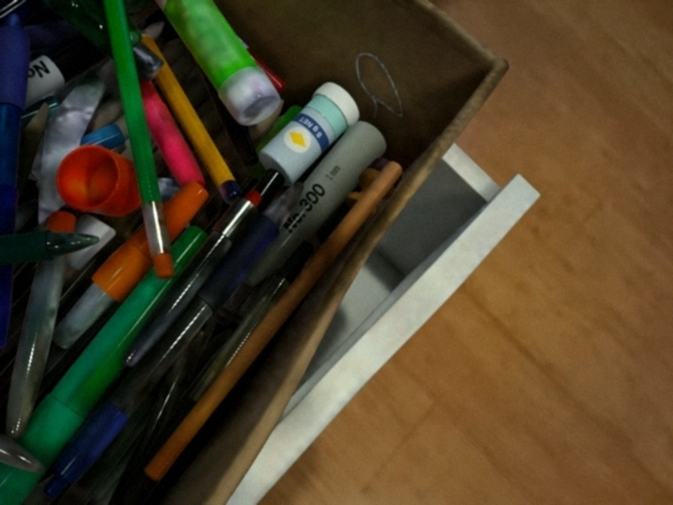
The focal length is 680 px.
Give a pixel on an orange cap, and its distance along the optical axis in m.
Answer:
(99,188), 0.265 m

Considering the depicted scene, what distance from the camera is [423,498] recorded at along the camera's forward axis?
748mm

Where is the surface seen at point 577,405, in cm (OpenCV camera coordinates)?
(29.9, 19.0, 84.2)

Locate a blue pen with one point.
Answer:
[126, 402]

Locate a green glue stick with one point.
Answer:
[216,39]

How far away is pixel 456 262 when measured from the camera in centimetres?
30.8

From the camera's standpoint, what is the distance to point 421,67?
27.3cm

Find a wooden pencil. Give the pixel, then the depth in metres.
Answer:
(254, 345), 0.235 metres

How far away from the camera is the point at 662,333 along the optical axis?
3.009 feet

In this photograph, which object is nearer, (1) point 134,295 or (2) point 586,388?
(1) point 134,295

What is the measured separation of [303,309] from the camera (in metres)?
0.29

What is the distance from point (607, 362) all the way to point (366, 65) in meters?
0.71

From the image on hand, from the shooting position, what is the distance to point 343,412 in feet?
2.48

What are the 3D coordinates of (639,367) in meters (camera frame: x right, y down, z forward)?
(0.397, 0.151, 0.887)

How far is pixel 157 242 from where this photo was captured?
237 mm

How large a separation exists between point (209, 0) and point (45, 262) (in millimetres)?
129

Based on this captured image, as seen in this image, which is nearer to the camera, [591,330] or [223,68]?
[223,68]

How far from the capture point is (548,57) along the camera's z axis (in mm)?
1040

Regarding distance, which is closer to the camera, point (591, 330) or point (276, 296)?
point (276, 296)

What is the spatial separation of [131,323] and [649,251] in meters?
0.89

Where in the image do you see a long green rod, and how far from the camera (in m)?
[147,201], 0.241 m

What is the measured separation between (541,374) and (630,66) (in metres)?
0.56

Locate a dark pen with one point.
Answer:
(151,328)
